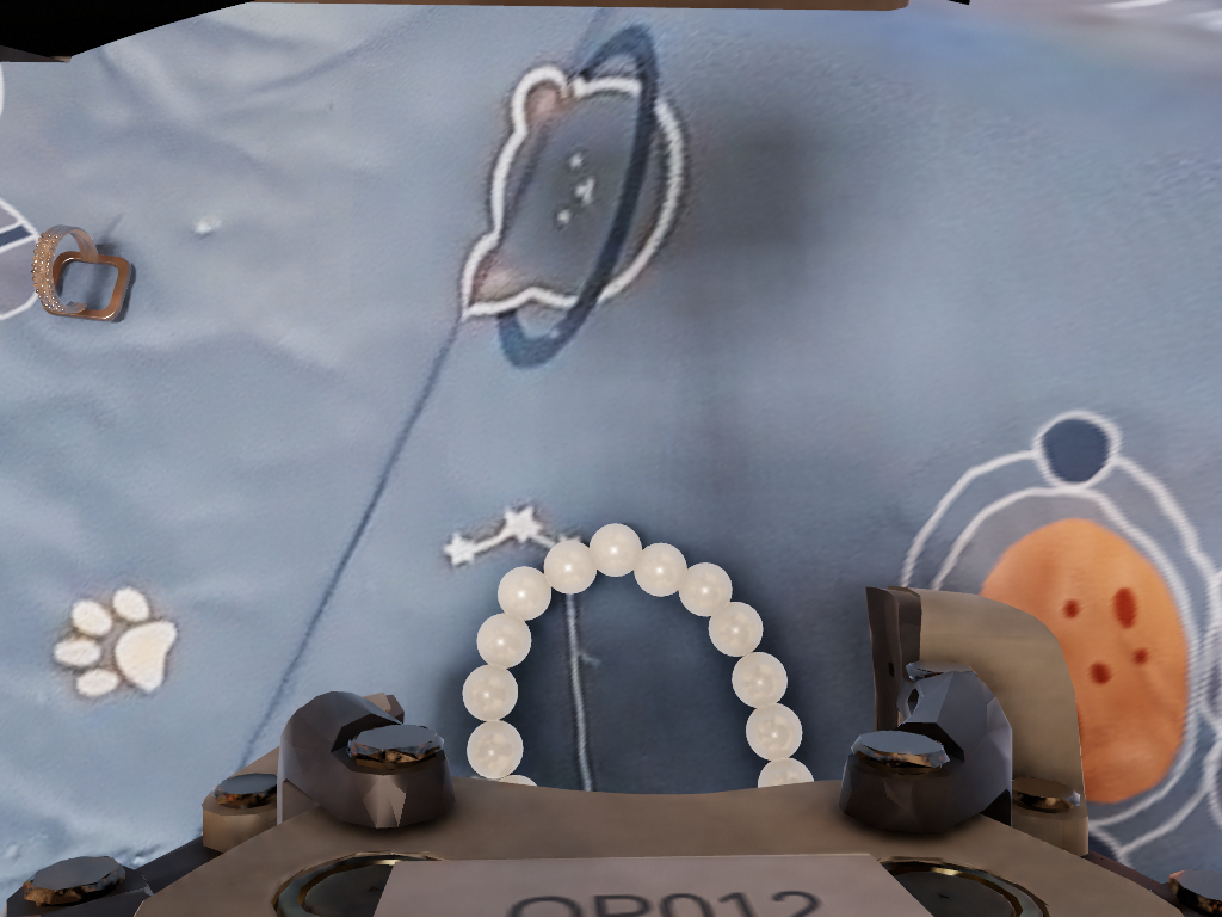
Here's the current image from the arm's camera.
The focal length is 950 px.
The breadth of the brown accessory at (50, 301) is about 1.9 cm.
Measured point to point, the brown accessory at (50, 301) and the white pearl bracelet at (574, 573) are 11.5 cm apart.
